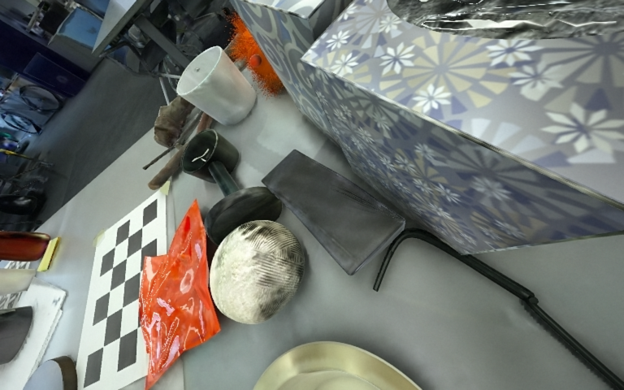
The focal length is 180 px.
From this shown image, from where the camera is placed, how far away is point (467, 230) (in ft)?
0.298

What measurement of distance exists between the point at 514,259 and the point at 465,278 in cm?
3.3

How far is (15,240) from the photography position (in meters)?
0.451

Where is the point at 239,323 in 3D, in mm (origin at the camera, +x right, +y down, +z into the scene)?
(-78, 138, 197)

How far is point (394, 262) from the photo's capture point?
0.514 feet

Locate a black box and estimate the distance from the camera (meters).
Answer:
(323,194), 0.152 meters

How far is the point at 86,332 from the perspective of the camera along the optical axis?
0.307m

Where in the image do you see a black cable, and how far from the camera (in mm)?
(591, 358), 97 mm

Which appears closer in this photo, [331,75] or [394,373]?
[331,75]

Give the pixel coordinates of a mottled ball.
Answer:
[266, 284]

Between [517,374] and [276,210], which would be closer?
[517,374]

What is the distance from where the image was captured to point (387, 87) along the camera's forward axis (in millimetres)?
62

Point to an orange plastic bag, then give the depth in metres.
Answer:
(182, 323), 0.208 metres

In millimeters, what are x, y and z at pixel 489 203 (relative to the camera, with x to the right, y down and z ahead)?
(59, 3, 61)

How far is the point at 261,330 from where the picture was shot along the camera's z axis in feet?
0.607

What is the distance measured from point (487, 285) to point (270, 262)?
15.5 centimetres

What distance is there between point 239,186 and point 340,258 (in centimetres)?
19.1

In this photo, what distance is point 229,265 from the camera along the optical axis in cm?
13.9

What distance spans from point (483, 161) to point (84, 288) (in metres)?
0.607

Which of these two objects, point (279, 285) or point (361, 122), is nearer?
point (361, 122)

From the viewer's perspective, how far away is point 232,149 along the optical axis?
265 millimetres
